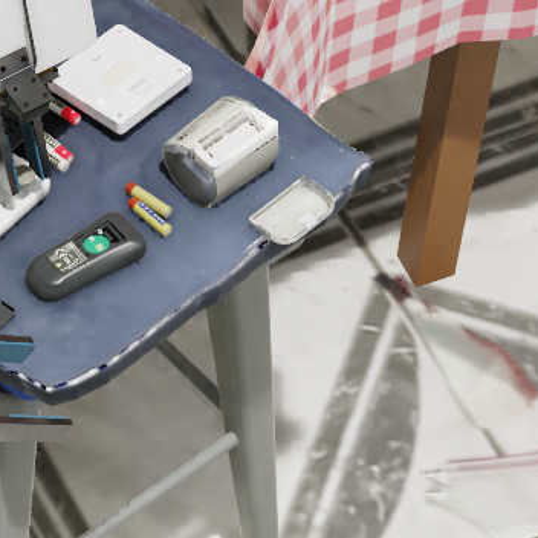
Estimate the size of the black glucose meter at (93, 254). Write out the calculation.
Physical span ≈ 9.8 cm
Endpoints: (32, 292), (137, 227)
Apparent span = sqrt((137 - 32)^2 + (292 - 227)^2) = 123 px
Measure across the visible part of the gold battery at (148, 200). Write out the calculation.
Physical span ≈ 4.3 cm
Endpoints: (126, 185), (170, 215)
Apparent span = sqrt((170 - 126)^2 + (215 - 185)^2) = 53 px
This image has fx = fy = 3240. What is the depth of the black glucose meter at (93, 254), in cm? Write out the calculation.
Depth = focal length * physical span / apparent span = 3240 * 9.8 / 123 = 258.1 cm
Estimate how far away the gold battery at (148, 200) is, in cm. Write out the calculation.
Depth = focal length * physical span / apparent span = 3240 * 4.3 / 53 = 262.9 cm
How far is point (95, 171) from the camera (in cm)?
257.5
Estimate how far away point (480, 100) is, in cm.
304.9
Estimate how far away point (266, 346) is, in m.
2.770
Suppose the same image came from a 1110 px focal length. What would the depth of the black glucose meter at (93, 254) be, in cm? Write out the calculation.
Depth = focal length * physical span / apparent span = 1110 * 9.8 / 123 = 88.4 cm
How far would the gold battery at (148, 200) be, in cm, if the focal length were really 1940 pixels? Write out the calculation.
Depth = focal length * physical span / apparent span = 1940 * 4.3 / 53 = 157.4 cm
